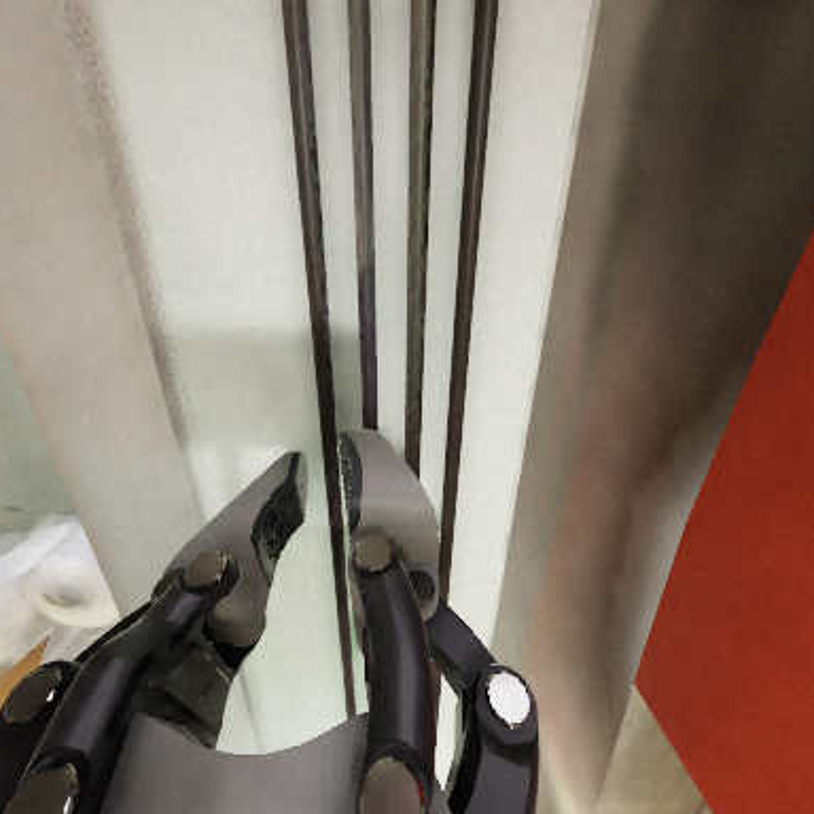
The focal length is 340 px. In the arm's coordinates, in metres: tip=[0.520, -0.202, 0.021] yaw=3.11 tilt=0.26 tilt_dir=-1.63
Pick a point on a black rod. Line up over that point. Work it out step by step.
Black rod: at (295, 20)
Spot straight below the gripper: (332, 451)
Error right in the picture ~ -0.001 m
Error up in the picture ~ 0.116 m
Picture right, in the arm's axes = (cos(yaw), sin(yaw)) = (cos(3.11), sin(3.11)) = (-1.000, 0.032)
Picture up, in the arm's axes = (-sin(yaw), cos(yaw)) = (-0.032, -1.000)
Move = error right * picture right + error up * picture up = -0.001 * (-1.000, 0.032) + 0.116 * (-0.032, -1.000) = (-0.003, -0.116) m
Target = tip + move = (0.520, -0.202) + (-0.003, -0.116) = (0.517, -0.318) m
Distance to move = sqrt((-0.003)**2 + (-0.116)**2) = 0.116 m
Lined up before the move (within 0.02 m)? 0.116 >= 0.02, so no
